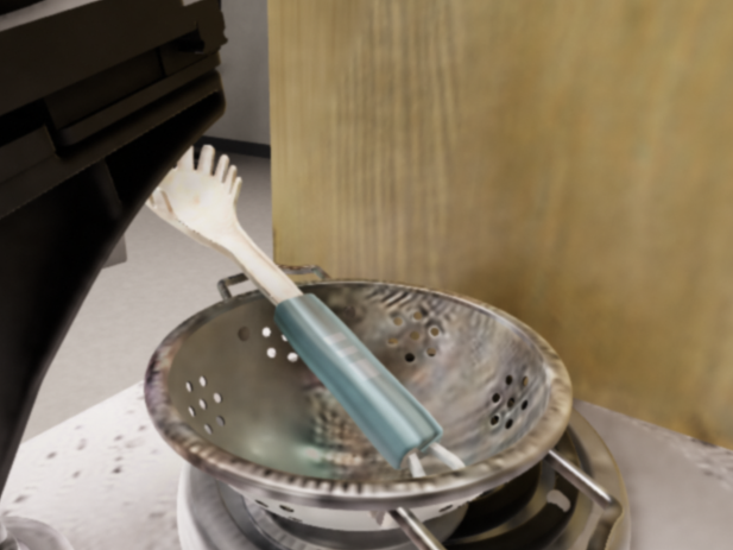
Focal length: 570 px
1. From the viewpoint of this shot, is the pasta fork near [386, 413] under 9.7 cm away? Return a boolean.
False
2. Is distance camera to the spot at pixel [275, 453] smaller than 40 cm? Return a boolean.
True
3. Quick one: depth of the spot at pixel [576, 482]?
Approx. 10.3 cm
4. How far apart, point to point, are the spot at pixel [275, 453] and the pasta fork near [386, 413]?
Approx. 3.5 cm
5. Looking at this photo, what's the depth of the spot at pixel [313, 443]?
Approx. 15.5 cm
6. Quick one: depth of the spot at pixel [44, 495]?
Approx. 16.8 cm
7. Could you check if the spot at pixel [26, 396] is closer to the camera than 20 cm? Return a boolean.
True
8. please estimate depth for the spot at pixel [410, 33]
Approx. 21.8 cm
